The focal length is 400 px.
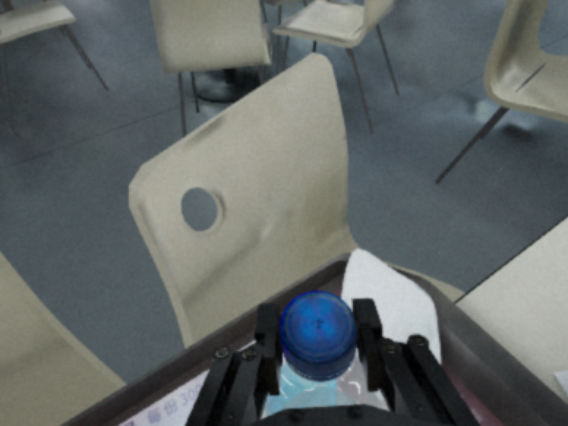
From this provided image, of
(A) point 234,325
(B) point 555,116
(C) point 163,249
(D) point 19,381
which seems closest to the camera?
(A) point 234,325

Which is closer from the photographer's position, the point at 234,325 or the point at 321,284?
the point at 234,325

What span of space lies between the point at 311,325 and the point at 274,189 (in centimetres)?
40.4

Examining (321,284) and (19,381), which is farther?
(19,381)

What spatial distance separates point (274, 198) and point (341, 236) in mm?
276

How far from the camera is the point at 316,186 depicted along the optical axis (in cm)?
64.5

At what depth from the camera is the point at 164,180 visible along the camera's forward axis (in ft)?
1.323

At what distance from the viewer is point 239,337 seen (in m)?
0.391

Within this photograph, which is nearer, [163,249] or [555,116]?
[163,249]

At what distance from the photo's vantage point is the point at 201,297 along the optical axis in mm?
491

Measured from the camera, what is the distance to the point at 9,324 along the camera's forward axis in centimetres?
43.6

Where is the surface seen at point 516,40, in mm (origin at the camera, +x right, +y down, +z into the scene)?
(781, -588, 1290)

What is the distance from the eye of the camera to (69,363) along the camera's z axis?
513mm

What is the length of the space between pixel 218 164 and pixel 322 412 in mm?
373

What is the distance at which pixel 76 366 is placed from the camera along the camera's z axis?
523 millimetres

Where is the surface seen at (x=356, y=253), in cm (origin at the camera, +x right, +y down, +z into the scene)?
(7.2, 3.7, 41.2)

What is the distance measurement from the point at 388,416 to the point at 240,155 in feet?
1.323

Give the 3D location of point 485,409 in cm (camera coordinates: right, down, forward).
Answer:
(15.7, 14.9, 33.7)

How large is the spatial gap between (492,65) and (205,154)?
1.113m

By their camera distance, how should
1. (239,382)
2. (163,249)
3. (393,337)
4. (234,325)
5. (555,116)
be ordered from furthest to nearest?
(555,116), (163,249), (234,325), (393,337), (239,382)

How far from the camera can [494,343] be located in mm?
352

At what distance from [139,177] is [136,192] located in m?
0.014

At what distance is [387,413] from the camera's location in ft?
0.397
